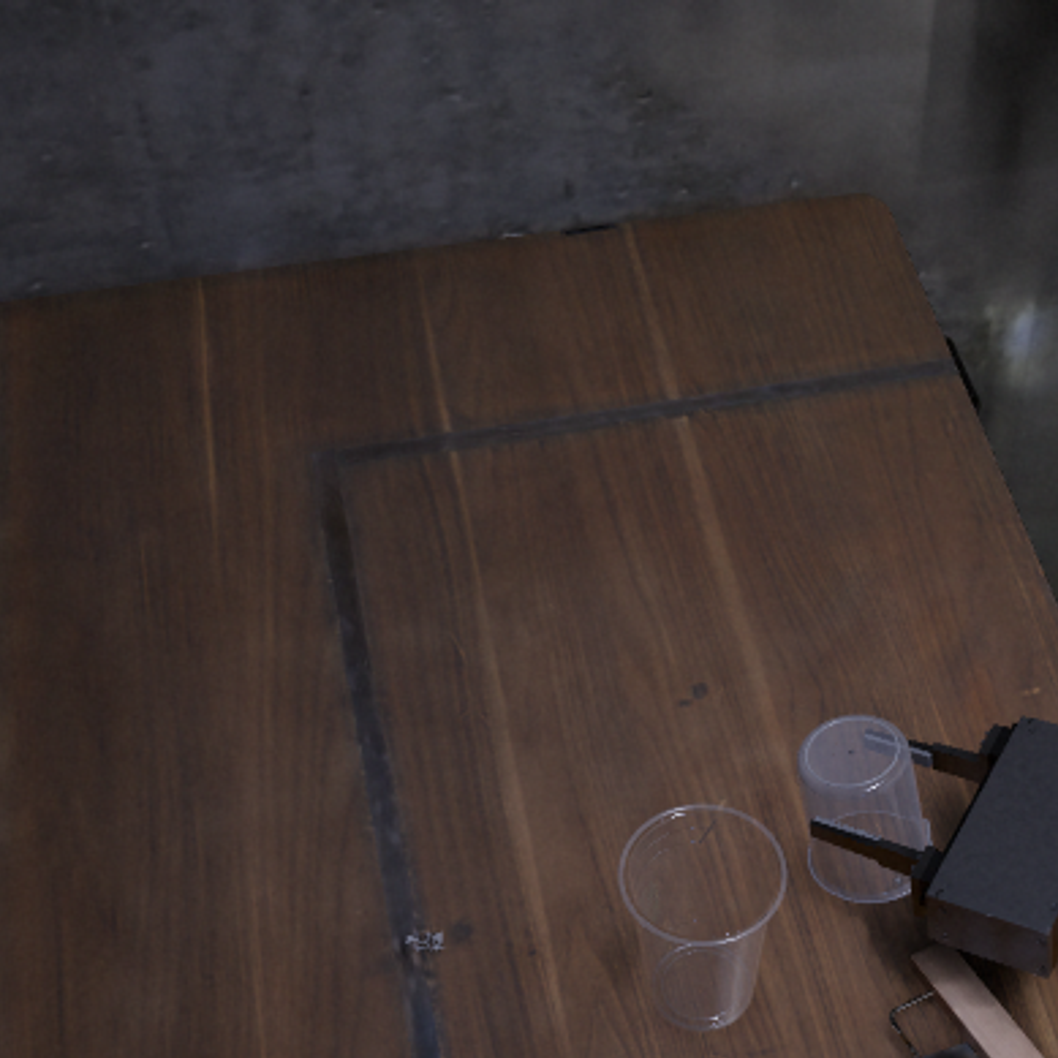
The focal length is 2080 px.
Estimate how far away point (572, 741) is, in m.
1.363
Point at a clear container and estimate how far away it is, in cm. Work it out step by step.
Position in the image: (711, 860)
Endpoints: (634, 917), (769, 917)
Apparent size = 769 - 634 = 135 px
Physical size ≈ 7.4 cm
Distance from the camera = focal length * physical size / apparent size = 2080 * 7.4 / 135 = 114.0 cm
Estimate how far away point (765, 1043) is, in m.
1.224
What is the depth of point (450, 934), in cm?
126.7
